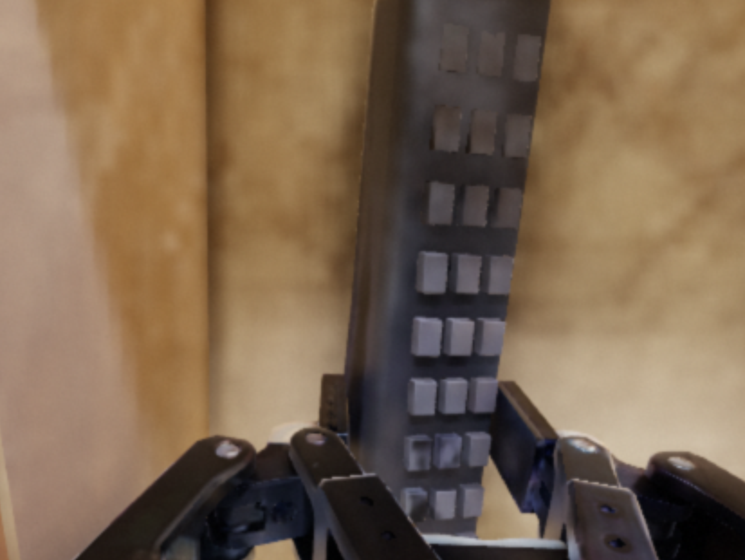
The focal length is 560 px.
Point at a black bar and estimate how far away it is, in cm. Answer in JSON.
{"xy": [421, 91], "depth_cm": 12.7}
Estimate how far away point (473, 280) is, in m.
0.14
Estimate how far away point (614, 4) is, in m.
0.15
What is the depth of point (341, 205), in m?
0.17
